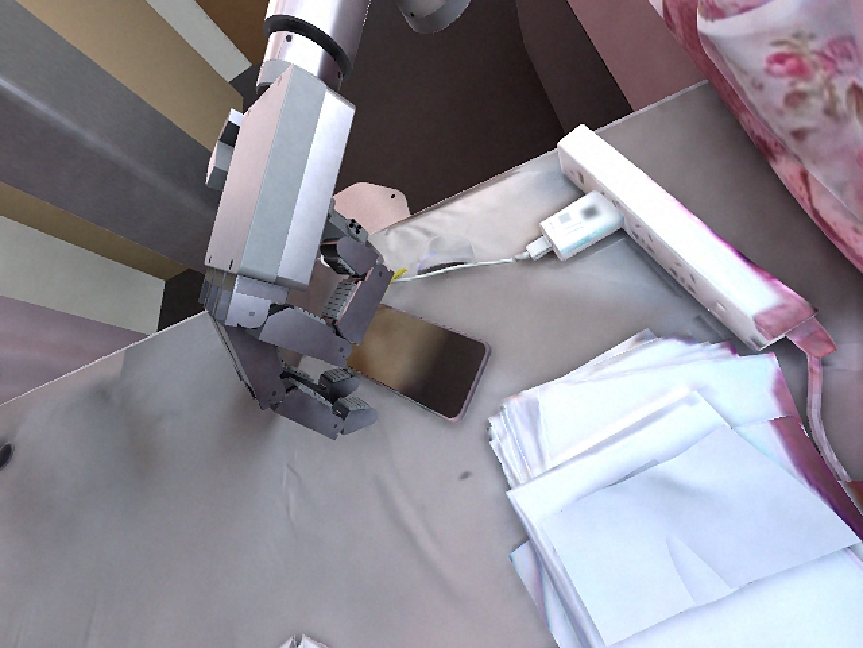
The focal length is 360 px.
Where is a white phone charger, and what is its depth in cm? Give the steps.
Pixel: (557, 232)
Endpoints: (555, 213), (577, 252)
Apparent span = sqrt((577 - 555)^2 + (252 - 213)^2) = 45 px
True span: about 4.0 cm
Distance = focal length * true span / apparent span = 360 * 4.0 / 45 = 32.0 cm
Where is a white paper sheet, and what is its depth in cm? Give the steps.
Pixel: (712, 535)
Endpoints: (577, 590), (796, 480)
Apparent span = sqrt((796 - 577)^2 + (590 - 480)^2) = 245 px
True span: about 13.6 cm
Distance = focal length * true span / apparent span = 360 * 13.6 / 245 = 20.0 cm
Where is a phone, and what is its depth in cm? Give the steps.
Pixel: (402, 363)
Endpoints: (399, 396), (432, 321)
Apparent span = sqrt((432 - 399)^2 + (396 - 321)^2) = 82 px
True span: about 8.0 cm
Distance = focal length * true span / apparent span = 360 * 8.0 / 82 = 35.1 cm
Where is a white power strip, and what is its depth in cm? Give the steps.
Pixel: (713, 265)
Endpoints: (558, 150), (820, 357)
Apparent span = sqrt((820 - 558)^2 + (357 - 150)^2) = 334 px
True span: about 24.1 cm
Distance = focal length * true span / apparent span = 360 * 24.1 / 334 = 26.0 cm
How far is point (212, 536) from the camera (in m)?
0.395
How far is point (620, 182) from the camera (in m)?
0.288
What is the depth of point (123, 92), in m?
0.467
